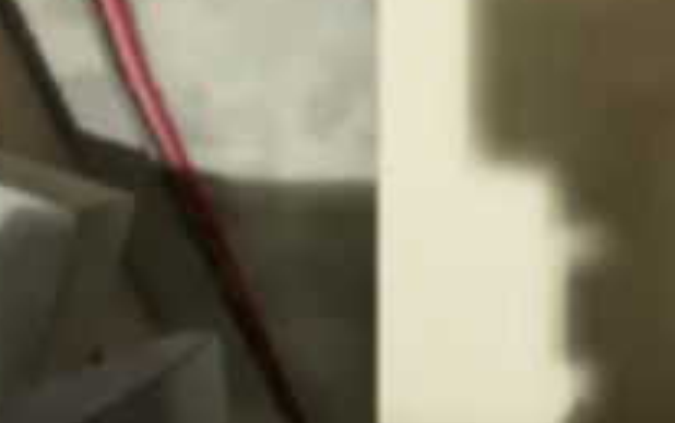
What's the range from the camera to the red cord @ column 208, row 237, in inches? Approximately 6.6 inches.
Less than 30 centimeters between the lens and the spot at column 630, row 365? Yes.
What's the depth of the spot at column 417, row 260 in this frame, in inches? Approximately 5.1 inches.
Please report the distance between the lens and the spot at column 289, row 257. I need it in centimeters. Approximately 16.8 centimeters.
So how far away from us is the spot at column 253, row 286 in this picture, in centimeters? Approximately 17.0 centimeters.
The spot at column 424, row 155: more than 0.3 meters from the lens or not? No.
